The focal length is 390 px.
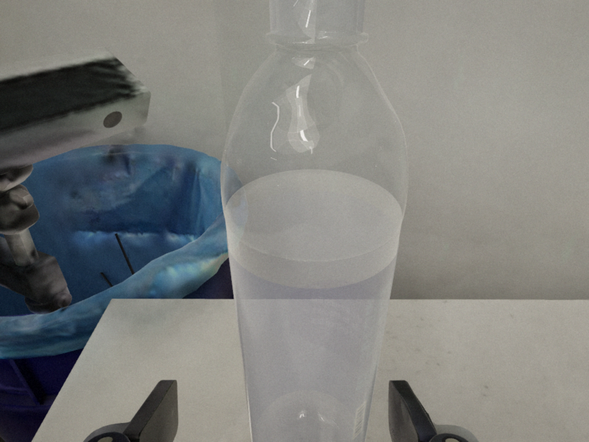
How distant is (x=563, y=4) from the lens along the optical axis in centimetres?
39.9

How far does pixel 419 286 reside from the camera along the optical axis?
0.686m

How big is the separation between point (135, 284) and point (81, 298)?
53.4 cm

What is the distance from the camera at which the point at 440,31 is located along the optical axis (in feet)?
1.625

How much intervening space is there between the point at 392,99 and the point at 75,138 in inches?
18.50

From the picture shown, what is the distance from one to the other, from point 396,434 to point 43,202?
0.861 metres

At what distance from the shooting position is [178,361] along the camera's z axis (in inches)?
13.25

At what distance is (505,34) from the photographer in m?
0.446

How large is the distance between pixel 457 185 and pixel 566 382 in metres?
0.304

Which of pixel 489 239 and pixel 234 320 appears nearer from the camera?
pixel 234 320

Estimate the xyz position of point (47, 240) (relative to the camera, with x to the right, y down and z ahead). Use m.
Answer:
(-0.516, 0.041, 0.811)

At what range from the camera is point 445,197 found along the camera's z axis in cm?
58.1

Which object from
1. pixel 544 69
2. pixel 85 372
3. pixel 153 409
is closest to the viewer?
pixel 153 409

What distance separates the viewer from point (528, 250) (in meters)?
0.523

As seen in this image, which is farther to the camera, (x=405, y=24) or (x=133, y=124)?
(x=405, y=24)

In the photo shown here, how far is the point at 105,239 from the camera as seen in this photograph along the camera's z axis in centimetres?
89.7

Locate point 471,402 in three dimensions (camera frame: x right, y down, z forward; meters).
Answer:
(0.139, 0.141, 0.303)
